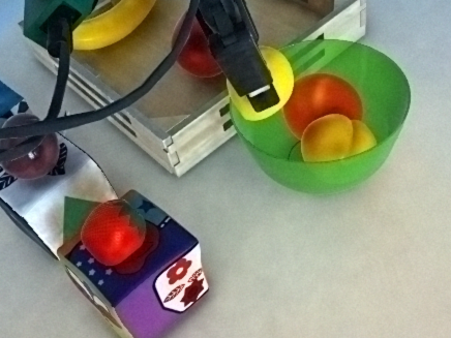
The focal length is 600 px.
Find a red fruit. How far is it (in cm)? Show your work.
Location: (110, 232)
Edges: (91, 254), (135, 209)
Size in pixels = √((135 − 91)² + (254 − 209)²) = 63 px
Physical size ≈ 4.5 cm
Distance = focal length × physical size / size in pixels = 600 × 4.5 / 63 = 42.9 cm
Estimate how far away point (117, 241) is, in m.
0.421
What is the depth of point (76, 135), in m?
0.656
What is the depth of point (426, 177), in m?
0.543
